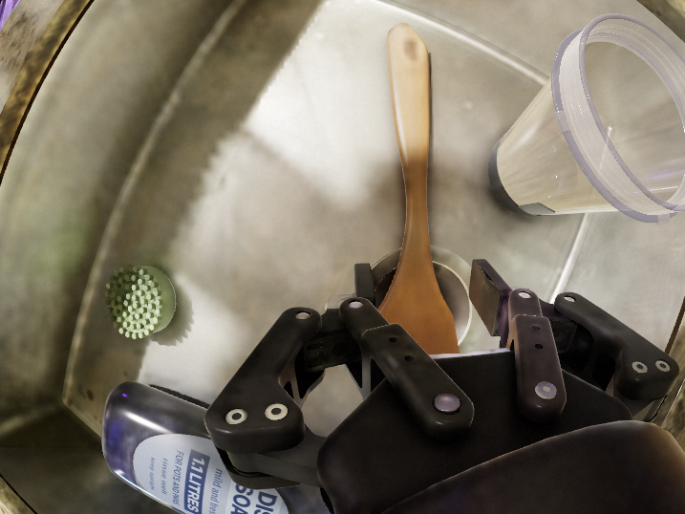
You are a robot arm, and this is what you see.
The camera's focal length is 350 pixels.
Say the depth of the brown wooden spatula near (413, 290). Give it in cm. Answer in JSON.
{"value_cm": 25.7}
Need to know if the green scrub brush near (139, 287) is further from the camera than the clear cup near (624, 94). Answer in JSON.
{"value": true}
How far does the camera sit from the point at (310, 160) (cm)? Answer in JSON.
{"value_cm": 27.0}
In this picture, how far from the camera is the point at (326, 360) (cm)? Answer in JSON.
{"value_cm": 11.9}
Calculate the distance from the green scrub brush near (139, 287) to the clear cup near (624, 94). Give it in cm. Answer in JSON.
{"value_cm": 37.5}
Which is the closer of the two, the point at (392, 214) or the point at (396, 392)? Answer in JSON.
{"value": "point at (396, 392)"}
